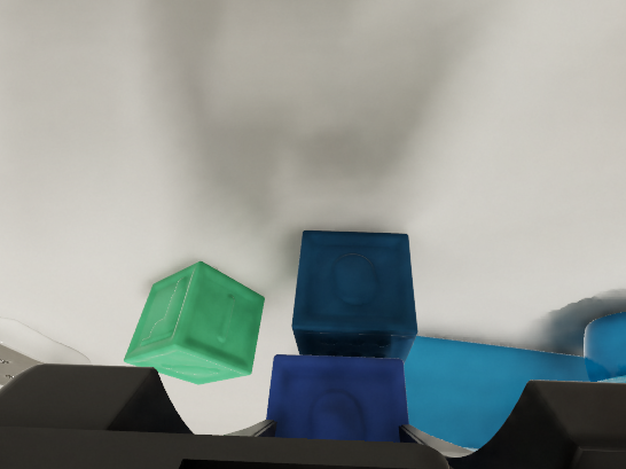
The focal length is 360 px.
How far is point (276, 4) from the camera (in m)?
0.101
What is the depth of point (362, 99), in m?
0.123
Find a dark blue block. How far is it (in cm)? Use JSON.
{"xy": [353, 317], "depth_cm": 15.6}
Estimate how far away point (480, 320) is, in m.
0.256
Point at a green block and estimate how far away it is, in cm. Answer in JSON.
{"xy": [211, 309], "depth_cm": 20.8}
